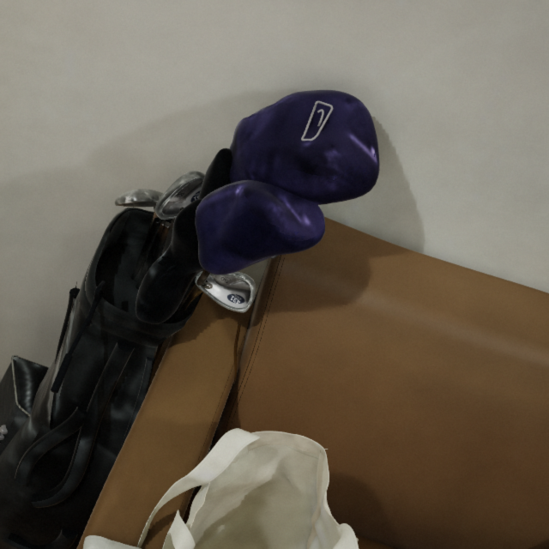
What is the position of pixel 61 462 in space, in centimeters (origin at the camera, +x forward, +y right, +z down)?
(159.5, -33.0, 29.1)

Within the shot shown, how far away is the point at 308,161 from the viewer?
1.17m

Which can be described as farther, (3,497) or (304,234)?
(3,497)

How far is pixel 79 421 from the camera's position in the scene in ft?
4.99

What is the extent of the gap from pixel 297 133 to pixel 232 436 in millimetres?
368

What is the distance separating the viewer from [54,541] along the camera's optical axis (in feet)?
5.73

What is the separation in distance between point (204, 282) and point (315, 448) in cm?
26.3

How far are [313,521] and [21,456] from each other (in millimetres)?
521

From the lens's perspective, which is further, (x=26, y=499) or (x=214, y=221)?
(x=26, y=499)

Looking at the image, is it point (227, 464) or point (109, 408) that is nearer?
point (227, 464)

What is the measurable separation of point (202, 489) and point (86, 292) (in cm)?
33.3

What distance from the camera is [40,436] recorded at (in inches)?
63.00

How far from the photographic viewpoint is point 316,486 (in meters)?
1.35

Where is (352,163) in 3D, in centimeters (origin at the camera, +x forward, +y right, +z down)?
(118.6, 9.0, -12.8)

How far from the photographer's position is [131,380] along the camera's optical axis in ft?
4.91

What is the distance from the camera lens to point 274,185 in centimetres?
119.7

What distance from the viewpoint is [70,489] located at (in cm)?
160.2
